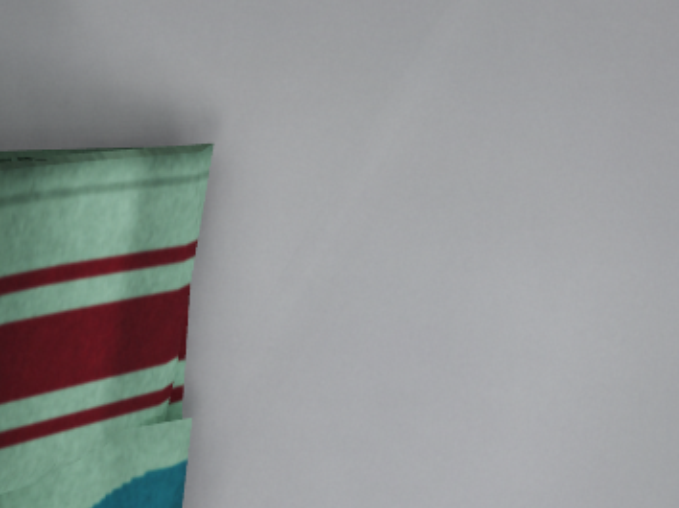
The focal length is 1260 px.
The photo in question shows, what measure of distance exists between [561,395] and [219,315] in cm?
11.7

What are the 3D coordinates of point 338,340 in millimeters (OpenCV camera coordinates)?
(0, 23, 338)

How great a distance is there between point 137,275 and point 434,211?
0.091 m

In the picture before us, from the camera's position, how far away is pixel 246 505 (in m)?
0.340

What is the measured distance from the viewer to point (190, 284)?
1.026ft

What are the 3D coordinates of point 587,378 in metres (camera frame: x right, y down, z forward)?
(0.074, 0.038, 0.383)

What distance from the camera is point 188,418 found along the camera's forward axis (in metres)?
0.313

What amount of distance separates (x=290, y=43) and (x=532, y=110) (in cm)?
7.5

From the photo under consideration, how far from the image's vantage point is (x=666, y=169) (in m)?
0.373

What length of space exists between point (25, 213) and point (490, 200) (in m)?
0.141

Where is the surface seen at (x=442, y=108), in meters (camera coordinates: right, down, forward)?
(0.026, -0.038, 0.332)

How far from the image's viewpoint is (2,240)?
0.812ft

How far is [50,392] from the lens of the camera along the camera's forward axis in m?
0.278

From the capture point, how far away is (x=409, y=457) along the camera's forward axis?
1.183 ft

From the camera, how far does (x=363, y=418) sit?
34.9cm

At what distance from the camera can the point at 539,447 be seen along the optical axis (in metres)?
0.382
